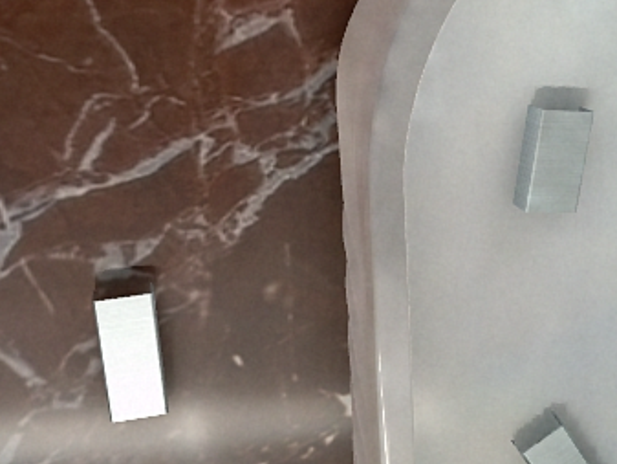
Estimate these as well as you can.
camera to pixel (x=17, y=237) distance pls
Pixel (x=17, y=237) sits about 177 millimetres away.
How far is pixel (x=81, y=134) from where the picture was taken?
I'd say 172 millimetres.
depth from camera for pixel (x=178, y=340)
Looks like 193 millimetres.
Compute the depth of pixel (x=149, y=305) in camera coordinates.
181 millimetres from the camera.
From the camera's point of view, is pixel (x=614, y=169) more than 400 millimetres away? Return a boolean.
false
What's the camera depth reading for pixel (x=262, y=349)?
Somewhere near 199 millimetres.
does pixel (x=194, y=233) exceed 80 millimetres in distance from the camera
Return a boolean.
true
